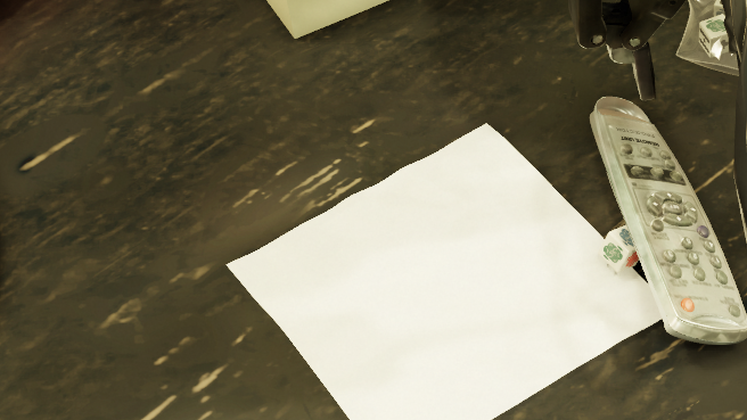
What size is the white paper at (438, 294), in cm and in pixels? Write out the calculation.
Physical span ≈ 16.4 cm
Edges: (313, 369), (578, 212)
Span in the image = √((578 − 313)² + (369 − 212)²) = 308 px
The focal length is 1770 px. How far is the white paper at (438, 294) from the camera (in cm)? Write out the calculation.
Depth = focal length × physical span ÷ span in the image = 1770 × 16.4 ÷ 308 = 94.2 cm
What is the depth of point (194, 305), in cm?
91.2
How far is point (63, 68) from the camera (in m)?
1.025
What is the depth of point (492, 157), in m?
0.963
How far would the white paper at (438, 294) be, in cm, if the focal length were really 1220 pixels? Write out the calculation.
Depth = focal length × physical span ÷ span in the image = 1220 × 16.4 ÷ 308 = 65.0 cm
